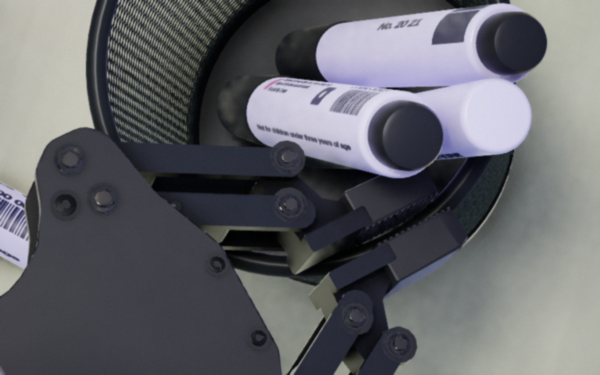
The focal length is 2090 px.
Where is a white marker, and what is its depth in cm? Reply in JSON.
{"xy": [480, 30], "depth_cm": 40.3}
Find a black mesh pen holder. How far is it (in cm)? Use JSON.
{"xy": [223, 60], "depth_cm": 54.5}
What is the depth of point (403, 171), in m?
0.404
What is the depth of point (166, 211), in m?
0.407
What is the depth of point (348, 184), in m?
0.536
